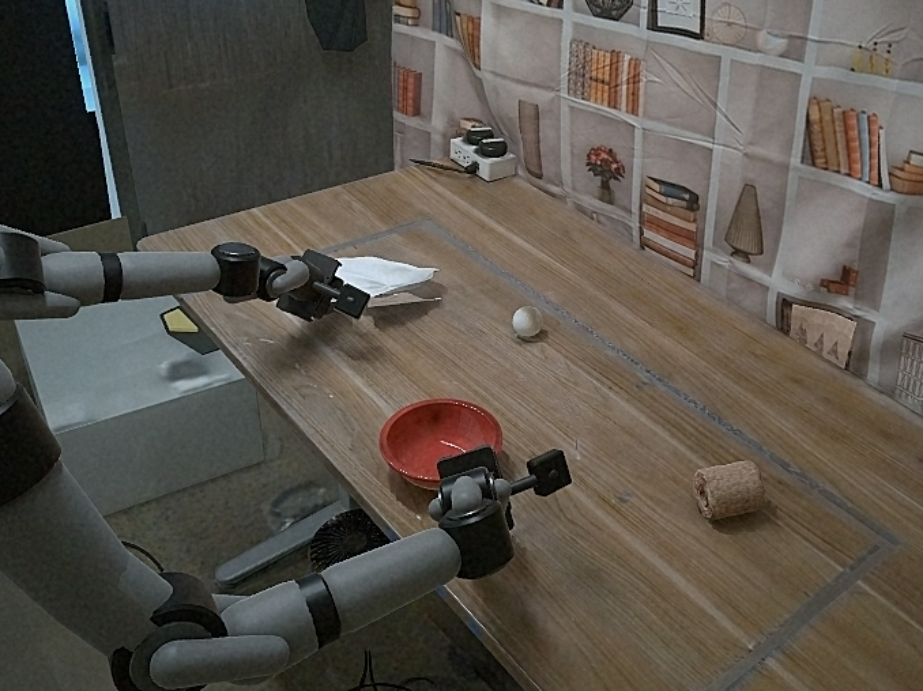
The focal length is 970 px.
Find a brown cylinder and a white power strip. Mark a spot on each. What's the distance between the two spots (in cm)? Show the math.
Brown cylinder: at (712, 489), depth: about 121.0 cm
White power strip: at (470, 158), depth: about 203.4 cm
Offset in the image plane: about 64.3 cm
Depth offset = 203.4 - 121.0 = 82.4 cm
Total distance = sqrt(offset in the image plane^2 + depth offset^2) = sqrt(64.3^2 + 82.4^2) = 104.5 cm
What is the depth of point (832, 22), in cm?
140.1
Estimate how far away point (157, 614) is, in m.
0.766
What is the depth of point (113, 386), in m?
2.261
